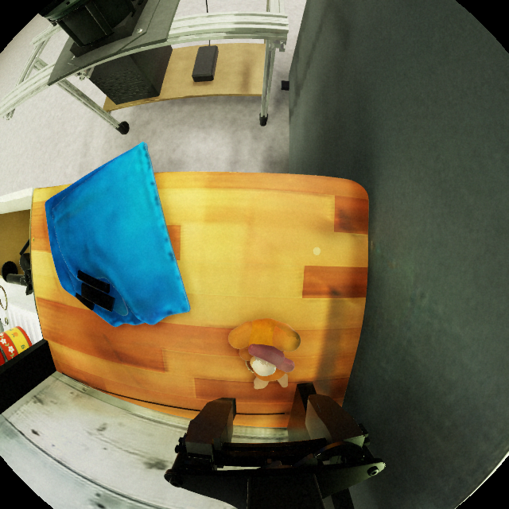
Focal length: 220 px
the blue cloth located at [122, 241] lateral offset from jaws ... left: 12.6 centimetres
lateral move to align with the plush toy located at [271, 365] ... right: 0.3 centimetres
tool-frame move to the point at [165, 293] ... left: 8.5 centimetres / up: 7.4 centimetres / forward: 4.7 centimetres
